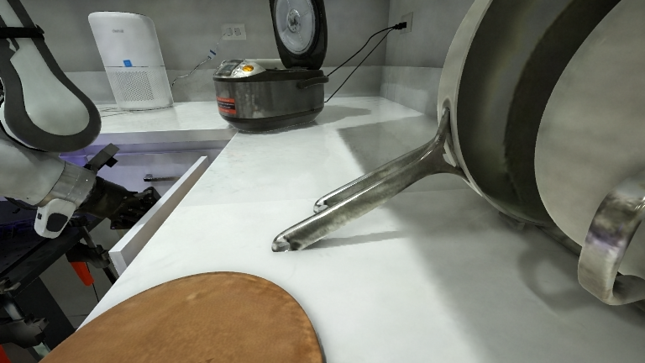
(1) Give me the range from the camera to the white air purifier at (138, 81).
Solution: 41.6 inches.
(2) What's the range from the camera to the spot at (109, 294)?
Solution: 8.7 inches.
(3) So how far away from us is the spot at (503, 271) in this picture?
Solution: 9.4 inches.
